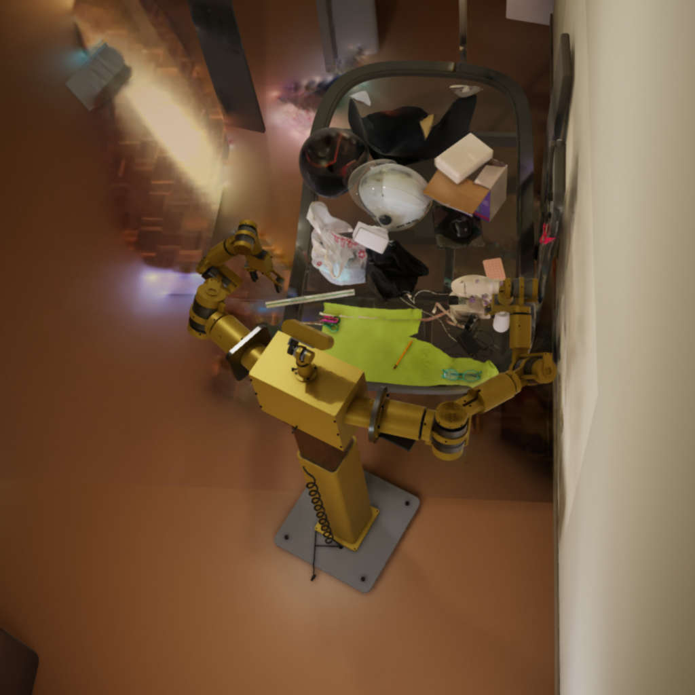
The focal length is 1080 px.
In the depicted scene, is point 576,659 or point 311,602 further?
point 311,602

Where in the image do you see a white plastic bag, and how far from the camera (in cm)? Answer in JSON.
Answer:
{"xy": [351, 264], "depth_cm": 398.2}

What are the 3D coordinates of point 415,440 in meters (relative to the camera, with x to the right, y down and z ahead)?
(0.206, 0.279, 3.252)

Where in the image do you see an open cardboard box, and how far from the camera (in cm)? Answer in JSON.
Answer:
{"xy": [478, 189], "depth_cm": 394.2}

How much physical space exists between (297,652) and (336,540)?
0.455 m

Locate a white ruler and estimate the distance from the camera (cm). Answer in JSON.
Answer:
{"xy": [296, 299], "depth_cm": 401.7}

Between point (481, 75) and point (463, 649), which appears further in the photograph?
point (481, 75)

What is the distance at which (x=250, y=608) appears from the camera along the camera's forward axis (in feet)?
13.824

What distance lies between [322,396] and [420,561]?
4.318 feet

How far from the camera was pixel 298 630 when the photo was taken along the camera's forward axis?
415.4cm

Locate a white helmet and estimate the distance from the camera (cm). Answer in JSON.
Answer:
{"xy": [376, 187], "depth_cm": 397.6}

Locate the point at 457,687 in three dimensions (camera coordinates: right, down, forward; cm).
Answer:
(40.8, 125.8, 399.2)

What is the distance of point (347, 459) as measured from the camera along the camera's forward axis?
3.698 meters

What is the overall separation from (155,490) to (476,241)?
5.526 feet

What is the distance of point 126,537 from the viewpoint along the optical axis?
14.464 ft

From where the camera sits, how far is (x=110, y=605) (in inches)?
168.32

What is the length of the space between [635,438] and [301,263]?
2183 mm

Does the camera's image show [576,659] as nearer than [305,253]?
Yes

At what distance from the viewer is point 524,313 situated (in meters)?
3.359

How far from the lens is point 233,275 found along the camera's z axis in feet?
12.360

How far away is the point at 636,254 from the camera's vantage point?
7.173 feet
